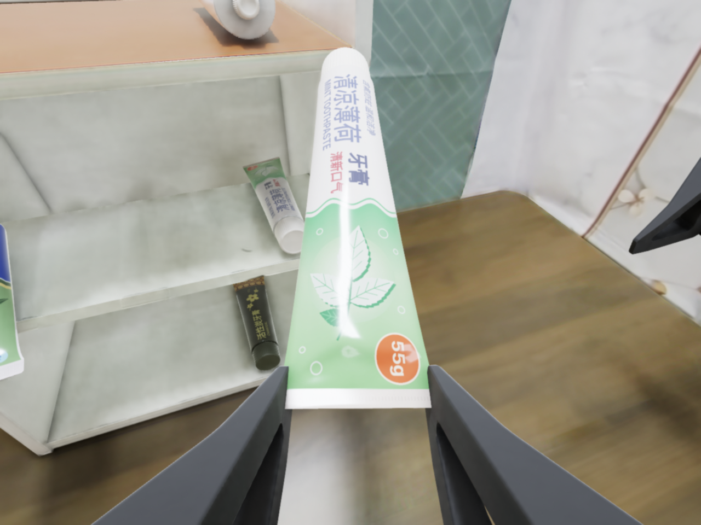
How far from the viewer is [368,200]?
12.9cm

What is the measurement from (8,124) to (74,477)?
360 mm

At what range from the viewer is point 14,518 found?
1.024 ft

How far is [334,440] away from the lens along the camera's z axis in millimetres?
363

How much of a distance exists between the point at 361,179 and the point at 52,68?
0.553 feet

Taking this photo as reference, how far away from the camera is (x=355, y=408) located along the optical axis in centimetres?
9.7

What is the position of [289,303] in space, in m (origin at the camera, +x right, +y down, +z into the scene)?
(-0.079, 0.053, 0.479)

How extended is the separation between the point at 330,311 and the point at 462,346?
0.378 m

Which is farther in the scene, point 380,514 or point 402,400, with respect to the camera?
point 380,514

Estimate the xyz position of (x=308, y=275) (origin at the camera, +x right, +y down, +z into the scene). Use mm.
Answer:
(-13, 4, 117)

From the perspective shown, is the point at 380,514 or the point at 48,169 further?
the point at 48,169

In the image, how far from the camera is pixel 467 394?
83 millimetres

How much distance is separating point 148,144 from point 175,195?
4.69 inches

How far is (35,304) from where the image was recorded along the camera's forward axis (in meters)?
0.267

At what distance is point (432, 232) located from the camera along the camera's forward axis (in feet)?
2.031

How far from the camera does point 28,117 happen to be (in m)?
0.391

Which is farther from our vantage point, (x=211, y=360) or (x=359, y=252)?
(x=211, y=360)
